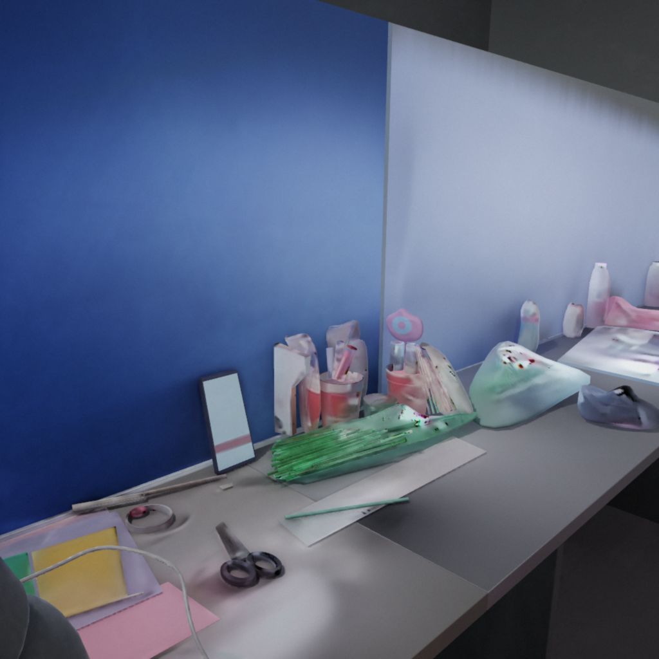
The wooden stick at <133, 497> and the spot at <503, 614>: which is further from the camera?

the spot at <503, 614>

What's the z-distance of the phone at <228, 430> from the camera? (Unit: inches)

39.4 inches

Of the two, the lavender sheet at <123, 535> and the spot at <412, 487>, which is closest to the camera?

the lavender sheet at <123, 535>

Of the two, the scissors at <236, 549> and the spot at <280, 440>, which one is farther back?

the spot at <280, 440>

Of the spot at <349, 444> and the spot at <2, 565>, which sits deeper in the scene?

the spot at <349, 444>

How far is the phone at <228, 430> to the wooden stick at <133, 497>? (Unit: inches)

7.2 inches

